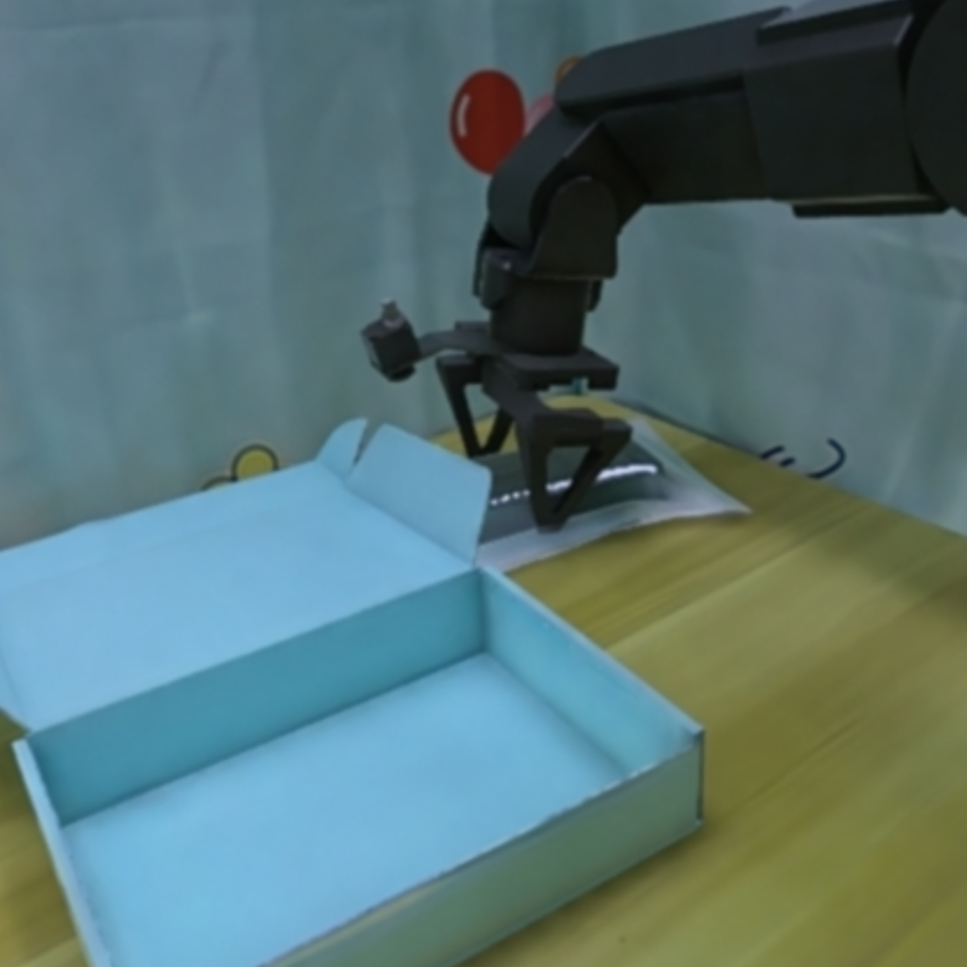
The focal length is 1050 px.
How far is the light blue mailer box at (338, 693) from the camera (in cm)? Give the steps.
Real size ~ 22.8 cm
Opposite edges: (42, 832), (536, 601)
Apparent size = sqrt((536 - 42)**2 + (832 - 601)**2) = 545 px
Distance from the camera = focal length * real size / apparent size = 1050 * 22.8 / 545 = 43.9 cm
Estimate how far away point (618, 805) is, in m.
0.384
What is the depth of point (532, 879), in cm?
37.4
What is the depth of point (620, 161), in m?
0.570
